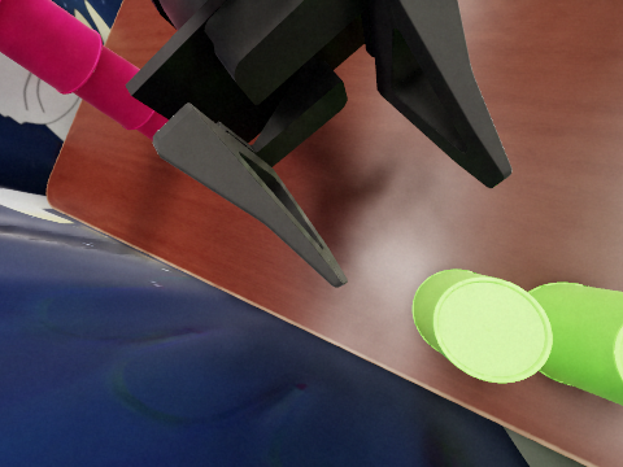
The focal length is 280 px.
Weighing the spot at pixel x=514, y=415 against the spot at pixel x=239, y=180 for camera distance, the nearer is the spot at pixel x=239, y=180.
In camera coordinates, the pink cup located at x=52, y=53 has a depth of 192 mm.
Of the spot at pixel x=369, y=14 and the spot at pixel x=565, y=56, the more remote from the camera is the spot at pixel x=565, y=56.
The spot at pixel x=65, y=13 is at a depth of 197 mm.
Measured in 3D, the distance from the spot at pixel x=239, y=180 to the pink cup located at x=52, y=53 is 225 mm.
The spot at pixel x=391, y=187 appears at a camera distance of 227 mm.
The range from the camera to the spot at pixel x=367, y=110 is 247 mm.
